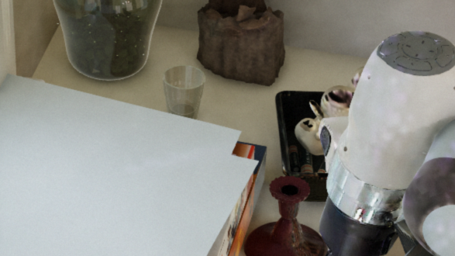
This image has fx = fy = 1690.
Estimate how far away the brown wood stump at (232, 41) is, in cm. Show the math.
Real span ≈ 10.8 cm
Endpoints: (198, 41), (283, 43)
Span in pixels = √((283 − 198)² + (43 − 41)²) = 85 px
Depth = focal length × real span ÷ span in pixels = 1690 × 10.8 ÷ 85 = 214.7 cm
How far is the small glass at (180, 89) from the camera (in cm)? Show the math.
Real span ≈ 4.8 cm
Endpoints: (163, 86), (203, 94)
Span in pixels = √((203 − 163)² + (94 − 86)²) = 41 px
Depth = focal length × real span ÷ span in pixels = 1690 × 4.8 ÷ 41 = 197.9 cm
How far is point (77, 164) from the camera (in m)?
1.794
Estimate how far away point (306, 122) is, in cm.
202.1
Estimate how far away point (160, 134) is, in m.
1.853
